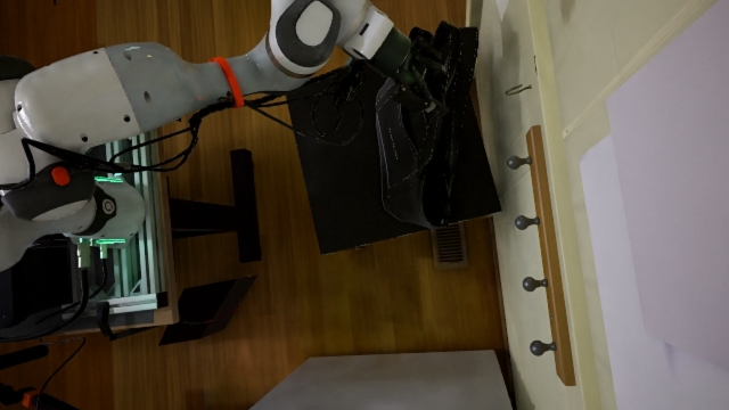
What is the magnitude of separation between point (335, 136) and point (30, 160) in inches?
36.88

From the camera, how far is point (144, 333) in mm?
1959

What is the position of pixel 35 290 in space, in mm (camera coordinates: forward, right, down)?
(1069, -797, 208)

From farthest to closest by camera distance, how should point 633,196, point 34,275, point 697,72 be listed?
point 34,275 → point 633,196 → point 697,72

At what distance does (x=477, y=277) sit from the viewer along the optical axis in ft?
5.512

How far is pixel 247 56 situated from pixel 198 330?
1300 millimetres

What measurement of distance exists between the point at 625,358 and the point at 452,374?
1076 mm

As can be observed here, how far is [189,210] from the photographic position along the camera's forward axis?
4.461ft

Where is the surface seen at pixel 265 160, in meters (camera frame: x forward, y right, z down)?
(1.894, -0.423, -0.193)

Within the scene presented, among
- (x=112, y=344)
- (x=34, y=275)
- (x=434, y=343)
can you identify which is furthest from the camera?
(x=112, y=344)

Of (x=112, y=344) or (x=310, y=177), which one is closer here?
(x=310, y=177)

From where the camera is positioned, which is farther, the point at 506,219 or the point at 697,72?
the point at 506,219

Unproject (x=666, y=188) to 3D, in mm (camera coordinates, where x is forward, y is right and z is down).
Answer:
(250, 171, -9)

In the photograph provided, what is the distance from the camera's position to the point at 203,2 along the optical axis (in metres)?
2.011

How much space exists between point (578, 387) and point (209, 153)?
5.814 feet

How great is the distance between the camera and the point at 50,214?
1.850 ft

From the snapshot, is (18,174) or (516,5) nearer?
(18,174)

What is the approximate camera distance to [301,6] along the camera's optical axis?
2.046ft

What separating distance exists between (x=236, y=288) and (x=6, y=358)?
76.3 centimetres

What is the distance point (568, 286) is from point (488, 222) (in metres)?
1.196

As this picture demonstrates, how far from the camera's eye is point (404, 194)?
112.9 cm

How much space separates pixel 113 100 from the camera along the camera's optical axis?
511mm

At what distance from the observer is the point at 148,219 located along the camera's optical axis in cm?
110.2
